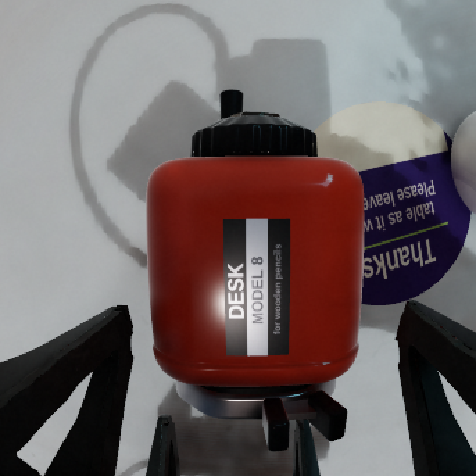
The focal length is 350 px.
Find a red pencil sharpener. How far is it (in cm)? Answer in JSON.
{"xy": [269, 196], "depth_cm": 8.2}
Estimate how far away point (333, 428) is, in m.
0.076
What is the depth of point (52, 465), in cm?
6.3
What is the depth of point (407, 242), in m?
0.200
